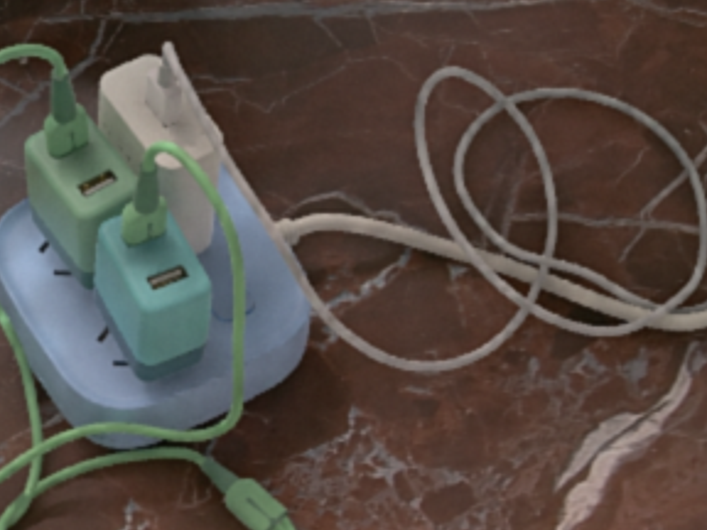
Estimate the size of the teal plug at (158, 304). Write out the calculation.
True size ≈ 5.8 cm
Endpoints: (118, 216), (187, 367)
Size in pixels = √((187 - 118)² + (367 - 216)²) = 166 px
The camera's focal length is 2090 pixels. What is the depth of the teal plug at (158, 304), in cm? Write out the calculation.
Distance = focal length · true size / size in pixels = 2090 · 5.8 / 166 = 73.0 cm
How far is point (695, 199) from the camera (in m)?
0.808
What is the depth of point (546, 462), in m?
0.751
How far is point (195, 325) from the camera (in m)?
0.691
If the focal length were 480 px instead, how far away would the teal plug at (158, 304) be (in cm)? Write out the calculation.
Distance = focal length · true size / size in pixels = 480 · 5.8 / 166 = 16.8 cm
